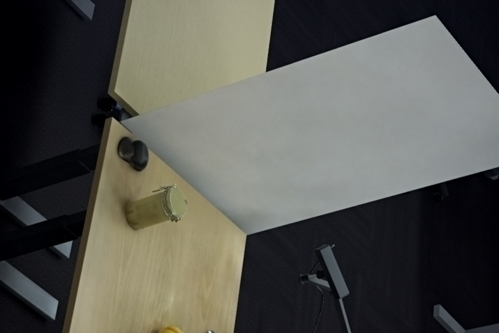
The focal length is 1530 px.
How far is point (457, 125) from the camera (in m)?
4.50
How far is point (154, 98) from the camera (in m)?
4.81
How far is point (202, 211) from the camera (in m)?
4.89
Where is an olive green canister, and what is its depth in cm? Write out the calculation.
Pixel: (146, 209)
Opposite edges: (124, 214), (186, 200)
Size in the image = sqrt((186 - 124)**2 + (214 - 200)**2) = 64 px
Actual size ~ 18.9 cm
Distance from the camera = focal length * actual size / size in the image = 1530 * 18.9 / 64 = 451.8 cm
